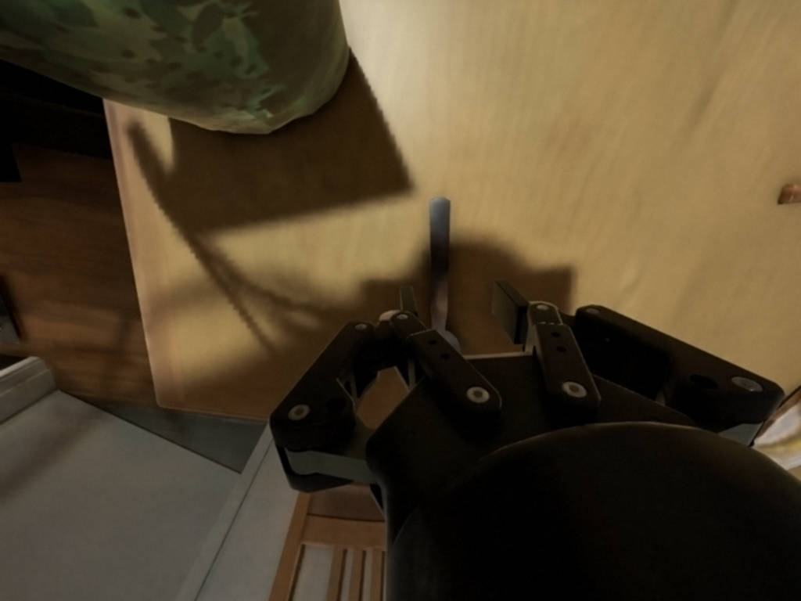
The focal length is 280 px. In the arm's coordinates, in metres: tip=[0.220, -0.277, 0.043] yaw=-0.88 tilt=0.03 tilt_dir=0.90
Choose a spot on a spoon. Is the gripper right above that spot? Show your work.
Spoon: pixel (438, 287)
Spot straight below the gripper: (446, 285)
Gap right in the picture ≈ -0.006 m
Gap up in the picture ≈ -0.001 m
Picture right, in the arm's axes = (cos(yaw), sin(yaw)) = (cos(-0.88), sin(-0.88)) = (0.637, -0.771)
Picture up, in the arm's axes = (-sin(yaw), cos(yaw)) = (0.771, 0.637)
Move = gap right * picture right + gap up * picture up = -0.006 * (0.637, -0.771) + (-0.001) * (0.771, 0.637) = (-0.005, 0.004) m
Goal = tip + move = (0.220, -0.277) + (-0.005, 0.004) = (0.215, -0.273) m
Distance to move = sqrt((-0.005)^2 + 0.004^2) = 0.006 m
Lined up (within 0.02 m)? 0.006 < 0.02, so yes
